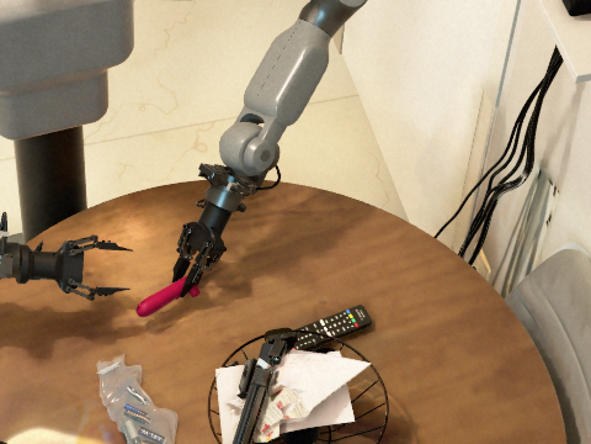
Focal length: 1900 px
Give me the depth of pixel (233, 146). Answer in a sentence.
The camera is 335 cm from pixel (233, 146).

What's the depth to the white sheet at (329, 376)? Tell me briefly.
323 cm from the camera.

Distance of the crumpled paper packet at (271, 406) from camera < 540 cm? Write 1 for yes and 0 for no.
1

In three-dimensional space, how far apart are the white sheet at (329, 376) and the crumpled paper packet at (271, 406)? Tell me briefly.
About 11 cm.

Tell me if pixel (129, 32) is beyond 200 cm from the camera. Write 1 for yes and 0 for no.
1

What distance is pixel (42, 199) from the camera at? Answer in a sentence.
Its depth is about 361 cm.

